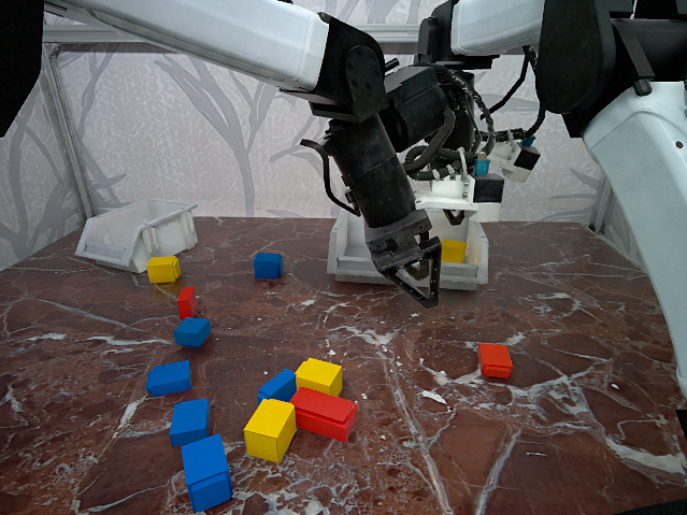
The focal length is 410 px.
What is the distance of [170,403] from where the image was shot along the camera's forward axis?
0.43 metres

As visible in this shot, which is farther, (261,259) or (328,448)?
(261,259)

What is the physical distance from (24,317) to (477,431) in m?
0.61

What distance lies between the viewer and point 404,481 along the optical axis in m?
0.35

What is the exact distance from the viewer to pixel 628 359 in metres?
0.49

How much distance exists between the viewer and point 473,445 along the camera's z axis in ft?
1.24

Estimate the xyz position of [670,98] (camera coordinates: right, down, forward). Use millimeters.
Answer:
(201, -98, 251)

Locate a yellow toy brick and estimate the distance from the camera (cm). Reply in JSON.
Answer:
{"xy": [163, 267], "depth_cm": 65.5}

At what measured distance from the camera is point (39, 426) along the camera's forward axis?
401 millimetres

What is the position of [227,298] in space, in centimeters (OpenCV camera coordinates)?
(-17.6, 6.2, 62.0)

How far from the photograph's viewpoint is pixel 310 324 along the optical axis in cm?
55.7

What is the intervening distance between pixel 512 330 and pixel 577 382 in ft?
0.34

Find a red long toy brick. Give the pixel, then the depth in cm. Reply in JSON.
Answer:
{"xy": [335, 417], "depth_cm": 37.9}

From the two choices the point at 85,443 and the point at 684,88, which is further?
the point at 85,443

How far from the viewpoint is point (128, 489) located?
0.34 meters

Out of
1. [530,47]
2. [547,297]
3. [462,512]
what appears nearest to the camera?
[462,512]

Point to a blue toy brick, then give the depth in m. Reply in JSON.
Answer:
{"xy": [199, 476], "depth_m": 0.316}

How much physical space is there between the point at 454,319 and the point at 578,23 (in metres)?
0.38

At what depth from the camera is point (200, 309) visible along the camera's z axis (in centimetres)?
59.3

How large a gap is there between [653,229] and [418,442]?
259mm
